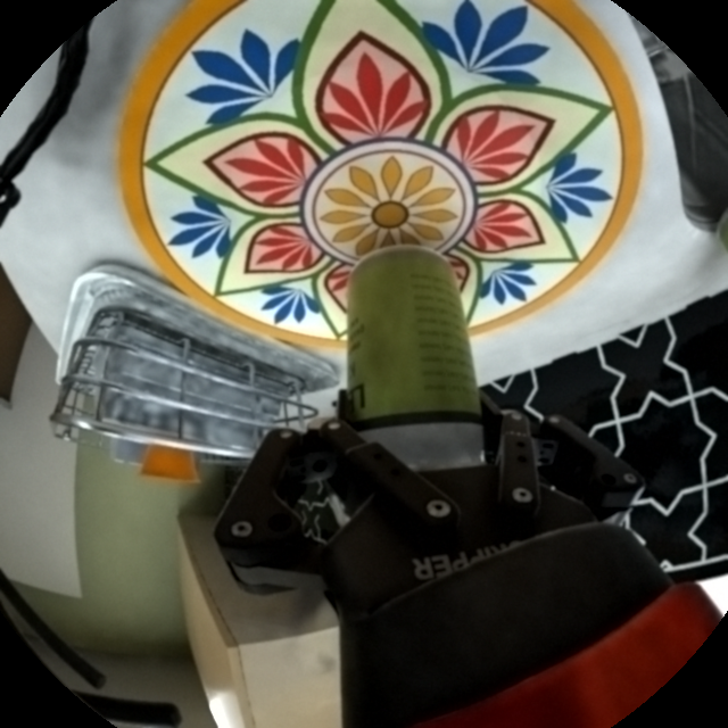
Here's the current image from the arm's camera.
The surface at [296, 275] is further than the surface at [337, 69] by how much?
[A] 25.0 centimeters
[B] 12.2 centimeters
B
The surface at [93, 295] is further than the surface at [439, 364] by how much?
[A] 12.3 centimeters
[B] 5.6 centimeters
B
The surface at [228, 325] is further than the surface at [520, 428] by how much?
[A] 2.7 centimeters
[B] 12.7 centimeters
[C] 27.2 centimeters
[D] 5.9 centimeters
B
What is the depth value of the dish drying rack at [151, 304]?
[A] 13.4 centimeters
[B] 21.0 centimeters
B
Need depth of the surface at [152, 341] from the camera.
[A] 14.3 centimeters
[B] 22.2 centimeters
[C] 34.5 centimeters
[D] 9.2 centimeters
B
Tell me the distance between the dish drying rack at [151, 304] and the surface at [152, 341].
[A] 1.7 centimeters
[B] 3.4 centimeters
B
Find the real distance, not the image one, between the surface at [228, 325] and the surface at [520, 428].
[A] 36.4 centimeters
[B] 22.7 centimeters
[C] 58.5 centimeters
B
